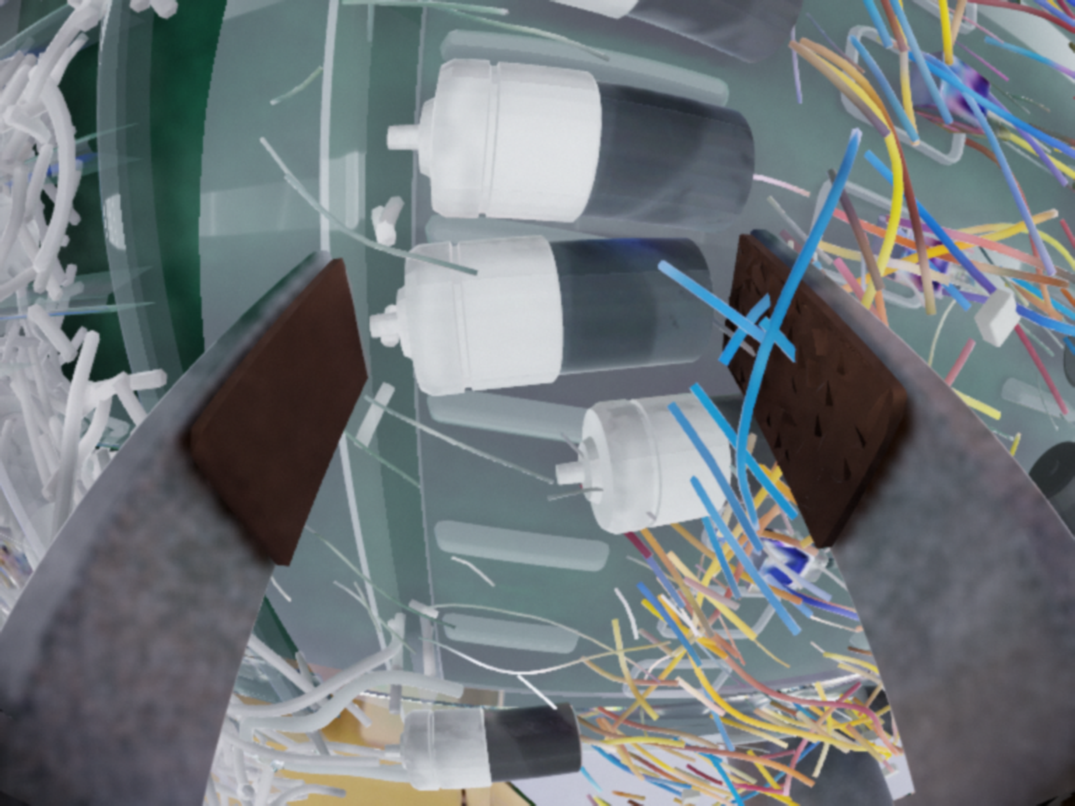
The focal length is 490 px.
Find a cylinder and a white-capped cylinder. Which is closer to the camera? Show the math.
Cylinder: at (494, 736), depth ≈ 12.0 cm
White-capped cylinder: at (549, 314), depth ≈ 7.5 cm
Comparison: 7.5 < 12.0
Answer: white-capped cylinder
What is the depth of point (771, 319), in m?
0.062
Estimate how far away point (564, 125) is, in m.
0.062
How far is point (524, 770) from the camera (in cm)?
11.6
